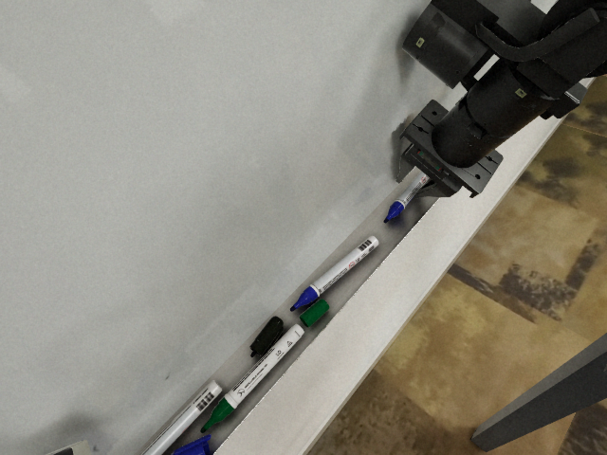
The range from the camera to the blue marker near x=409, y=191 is 45.4 centimetres.
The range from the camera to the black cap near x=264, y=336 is 36.0 centimetres.
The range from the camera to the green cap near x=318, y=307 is 37.2 centimetres.
